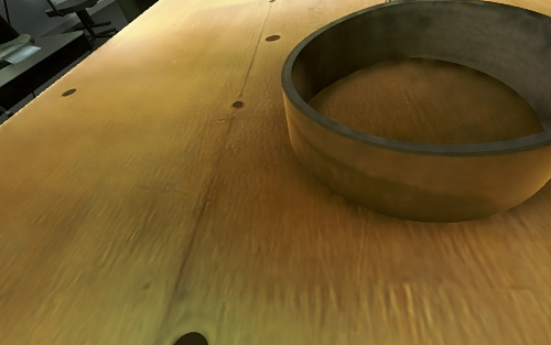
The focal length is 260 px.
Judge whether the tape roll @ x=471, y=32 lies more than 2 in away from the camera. yes
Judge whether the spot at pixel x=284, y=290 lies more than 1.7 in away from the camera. yes
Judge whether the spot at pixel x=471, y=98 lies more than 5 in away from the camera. no
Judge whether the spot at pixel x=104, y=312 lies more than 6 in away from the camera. no
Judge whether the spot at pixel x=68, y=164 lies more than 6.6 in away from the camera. no
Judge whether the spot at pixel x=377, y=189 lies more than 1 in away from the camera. yes
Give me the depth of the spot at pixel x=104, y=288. Estimated at 2.8 in.
